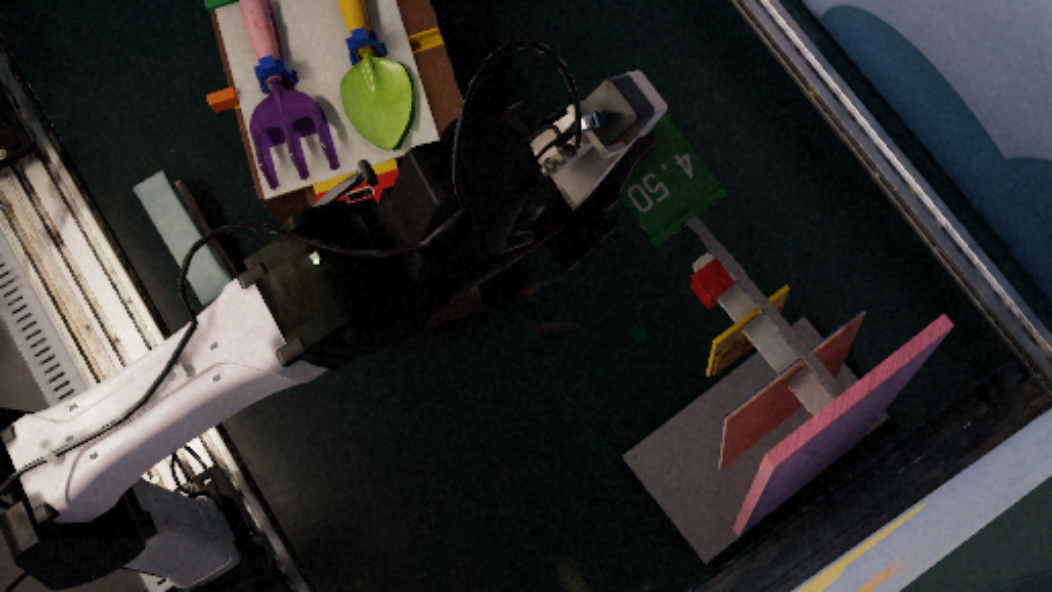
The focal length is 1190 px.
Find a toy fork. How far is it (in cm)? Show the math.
Location: (283, 107)
Edges: (269, 76), (302, 178)
Apparent span = sqrt((302 - 269)^2 + (178 - 76)^2) = 107 px
Actual span ≈ 11.2 cm
Distance from the camera = focal length * actual span / apparent span = 1190 * 11.2 / 107 = 124.6 cm
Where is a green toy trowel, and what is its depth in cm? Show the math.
Location: (367, 85)
Edges: (359, 132), (394, 61)
Apparent span = sqrt((394 - 359)^2 + (132 - 61)^2) = 79 px
Actual span ≈ 8.3 cm
Distance from the camera = focal length * actual span / apparent span = 1190 * 8.3 / 79 = 125.0 cm
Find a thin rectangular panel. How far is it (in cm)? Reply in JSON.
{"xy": [750, 418], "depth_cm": 90.9}
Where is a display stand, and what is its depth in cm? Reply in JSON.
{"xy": [729, 502], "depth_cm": 114.1}
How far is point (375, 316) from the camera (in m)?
0.682
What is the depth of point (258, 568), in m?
1.021
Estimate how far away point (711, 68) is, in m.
1.292
